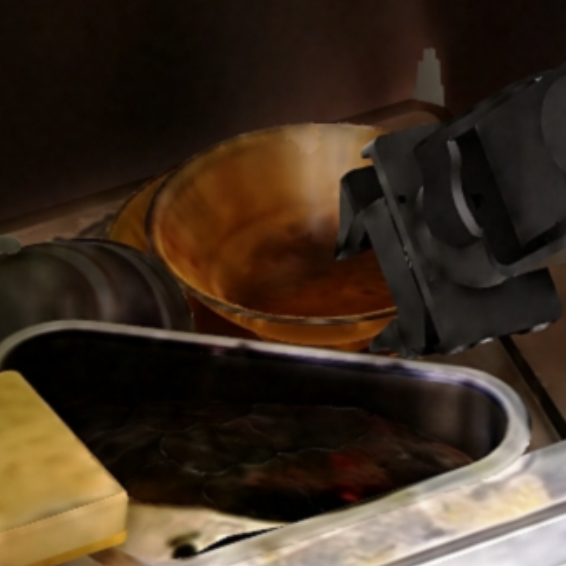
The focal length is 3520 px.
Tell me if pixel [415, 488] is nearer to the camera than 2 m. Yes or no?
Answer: yes
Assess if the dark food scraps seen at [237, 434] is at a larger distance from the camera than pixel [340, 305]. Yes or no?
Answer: no
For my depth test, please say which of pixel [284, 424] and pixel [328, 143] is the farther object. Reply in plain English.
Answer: The more distant is pixel [328, 143].
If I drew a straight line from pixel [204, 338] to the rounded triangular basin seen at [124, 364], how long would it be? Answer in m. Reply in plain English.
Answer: That's roughly 0.04 m.
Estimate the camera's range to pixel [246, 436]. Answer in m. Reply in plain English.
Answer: Estimated at 1.45 m.
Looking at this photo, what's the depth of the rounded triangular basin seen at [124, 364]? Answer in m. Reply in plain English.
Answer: 1.51 m.
